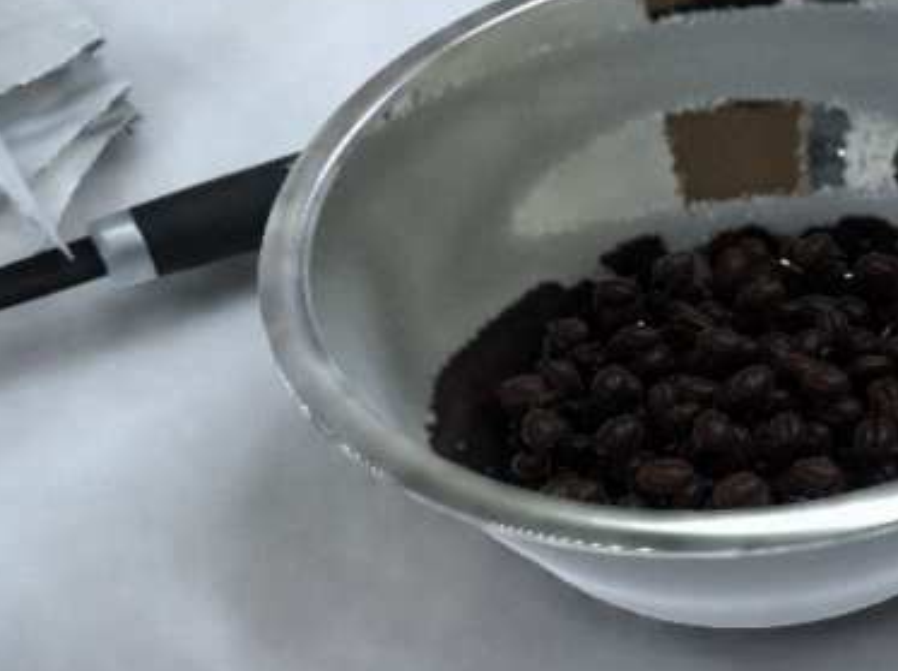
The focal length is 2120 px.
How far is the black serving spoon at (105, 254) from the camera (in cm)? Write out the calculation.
Actual size ≈ 1.9 cm
Edges: (94, 219), (116, 288)
Size in pixels = √((116 − 94)² + (288 − 219)²) = 72 px
Depth = focal length × actual size ÷ size in pixels = 2120 × 1.9 ÷ 72 = 55.9 cm
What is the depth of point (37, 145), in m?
0.59
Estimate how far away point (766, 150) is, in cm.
52.1
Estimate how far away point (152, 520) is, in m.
0.51
